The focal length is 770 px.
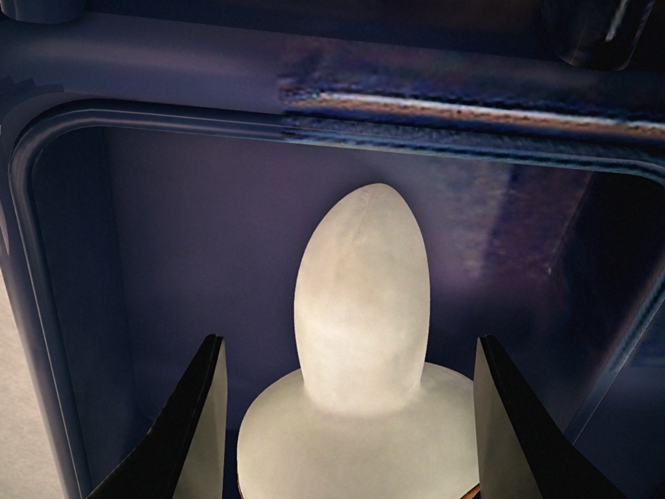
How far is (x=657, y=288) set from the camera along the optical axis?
0.392 ft

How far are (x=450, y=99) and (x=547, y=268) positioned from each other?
7.3 cm

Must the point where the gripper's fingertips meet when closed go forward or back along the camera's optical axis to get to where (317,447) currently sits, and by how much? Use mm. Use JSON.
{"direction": "forward", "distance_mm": 18}

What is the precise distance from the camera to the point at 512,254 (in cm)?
16.0

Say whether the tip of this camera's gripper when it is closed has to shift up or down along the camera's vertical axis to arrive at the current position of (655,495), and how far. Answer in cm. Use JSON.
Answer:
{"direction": "down", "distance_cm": 3.4}

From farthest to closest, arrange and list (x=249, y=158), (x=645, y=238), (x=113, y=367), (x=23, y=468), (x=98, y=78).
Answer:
(x=23, y=468) → (x=113, y=367) → (x=249, y=158) → (x=645, y=238) → (x=98, y=78)

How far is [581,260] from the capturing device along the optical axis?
0.147 m

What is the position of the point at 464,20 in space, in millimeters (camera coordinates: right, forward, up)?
(18, 103, 31)

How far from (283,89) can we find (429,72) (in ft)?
0.063

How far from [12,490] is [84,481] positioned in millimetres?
1688

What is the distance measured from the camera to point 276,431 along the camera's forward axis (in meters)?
0.157

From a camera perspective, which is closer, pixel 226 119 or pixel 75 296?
pixel 226 119

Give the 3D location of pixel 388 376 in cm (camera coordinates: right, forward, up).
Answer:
(1.0, 14.5, -2.4)

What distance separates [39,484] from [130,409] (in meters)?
1.615

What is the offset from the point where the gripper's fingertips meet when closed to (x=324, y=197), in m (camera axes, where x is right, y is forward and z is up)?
(-0.005, 0.016, 0.030)

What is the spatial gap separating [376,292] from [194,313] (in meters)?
0.060

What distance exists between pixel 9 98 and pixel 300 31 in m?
0.039

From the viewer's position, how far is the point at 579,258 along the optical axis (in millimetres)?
148

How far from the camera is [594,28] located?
93 mm

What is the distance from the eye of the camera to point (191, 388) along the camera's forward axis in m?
0.116

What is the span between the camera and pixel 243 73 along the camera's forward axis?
0.099 m

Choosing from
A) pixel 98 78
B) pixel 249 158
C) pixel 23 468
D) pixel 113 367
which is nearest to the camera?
pixel 98 78

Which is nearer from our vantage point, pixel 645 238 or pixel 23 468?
pixel 645 238

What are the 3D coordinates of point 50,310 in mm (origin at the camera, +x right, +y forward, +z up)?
(-47, 127, -10)

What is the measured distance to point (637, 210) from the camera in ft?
0.414

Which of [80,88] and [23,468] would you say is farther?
[23,468]

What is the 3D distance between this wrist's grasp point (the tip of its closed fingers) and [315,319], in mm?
10
